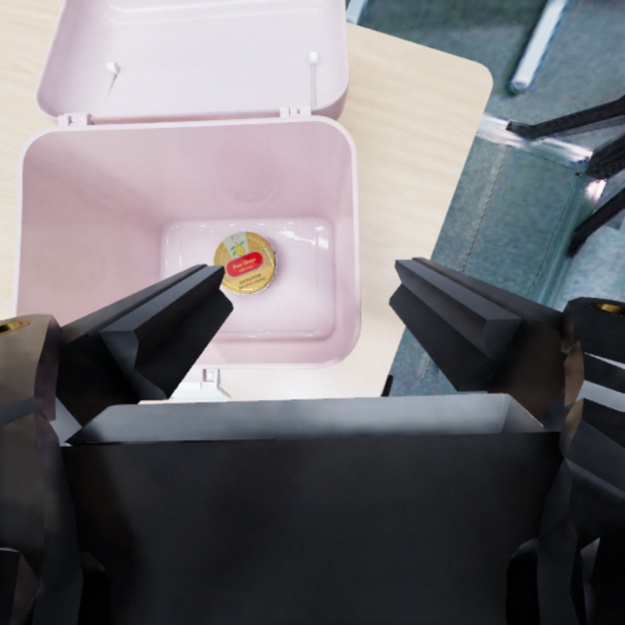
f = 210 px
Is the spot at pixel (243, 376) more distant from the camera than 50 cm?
Nope

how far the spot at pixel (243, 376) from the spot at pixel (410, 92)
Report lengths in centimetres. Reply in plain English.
Straight-line distance, the spot at pixel (243, 376) to the spot at pixel (410, 92): 40.5 cm.

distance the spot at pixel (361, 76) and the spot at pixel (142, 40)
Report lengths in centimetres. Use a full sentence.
The Euclidean distance from the spot at pixel (361, 76) to the spot at pixel (142, 40) measures 23.2 cm.

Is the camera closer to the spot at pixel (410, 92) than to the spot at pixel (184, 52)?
Nope

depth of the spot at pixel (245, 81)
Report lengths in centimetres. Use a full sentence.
From the viewpoint of this photo, the spot at pixel (245, 81) is 16.7 cm away.

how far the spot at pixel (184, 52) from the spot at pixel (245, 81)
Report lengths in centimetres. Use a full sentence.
Going straight from the spot at pixel (184, 52) to the spot at pixel (245, 81) covers 6.9 cm.

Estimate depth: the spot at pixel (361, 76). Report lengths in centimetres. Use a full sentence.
Seen from the camera, the spot at pixel (361, 76) lies at a depth of 26.2 cm.

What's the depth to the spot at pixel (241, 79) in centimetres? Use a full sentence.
In camera coordinates, the spot at pixel (241, 79) has a depth of 16.8 cm.

